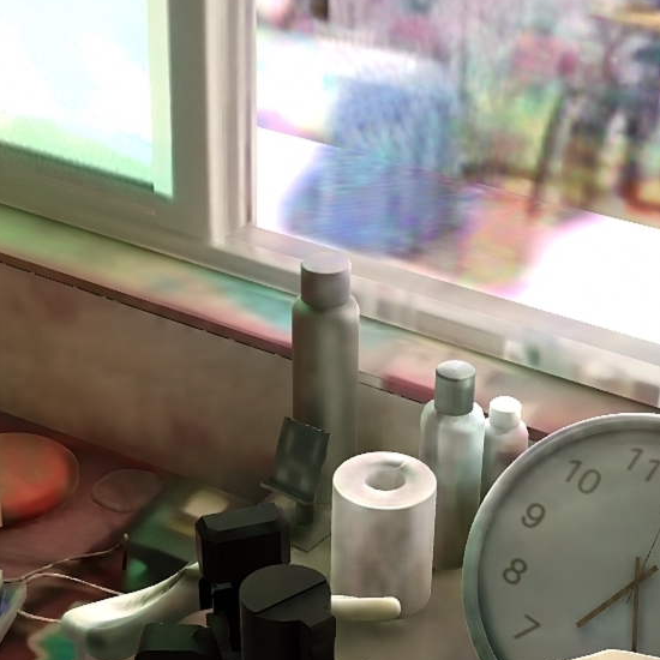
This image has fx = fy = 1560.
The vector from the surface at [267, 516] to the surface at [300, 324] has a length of 0.54 meters.
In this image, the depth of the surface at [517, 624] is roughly 1.38 meters.
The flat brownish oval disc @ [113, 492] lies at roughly 1.85 meters from the camera.
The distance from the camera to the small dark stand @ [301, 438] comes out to 1.59 meters.
